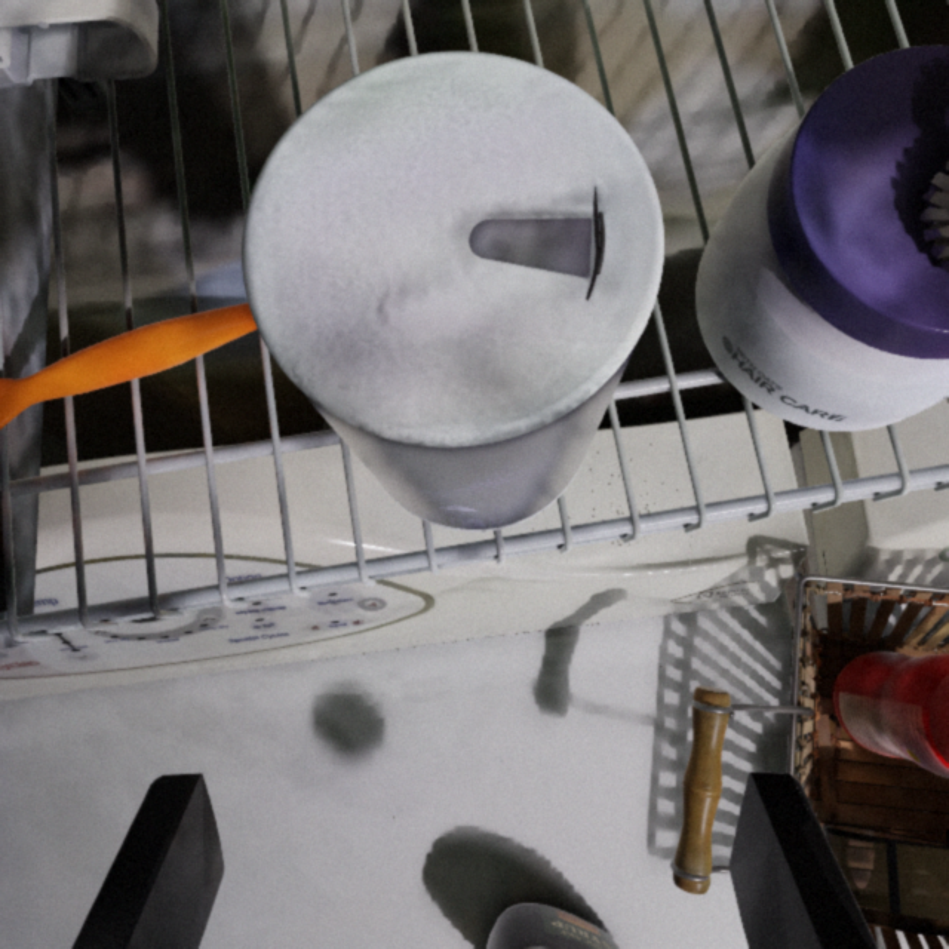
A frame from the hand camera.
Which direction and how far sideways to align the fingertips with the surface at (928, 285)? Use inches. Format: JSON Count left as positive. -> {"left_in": -4.8}
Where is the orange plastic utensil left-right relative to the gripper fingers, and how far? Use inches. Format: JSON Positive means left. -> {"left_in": 5.4}
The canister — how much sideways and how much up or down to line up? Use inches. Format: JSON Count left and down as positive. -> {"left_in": -0.1, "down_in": -2.7}
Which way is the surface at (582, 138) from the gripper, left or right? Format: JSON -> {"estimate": "right"}
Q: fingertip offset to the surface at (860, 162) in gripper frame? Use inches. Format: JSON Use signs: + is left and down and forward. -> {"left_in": -4.2, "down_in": -3.1, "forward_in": 5.5}
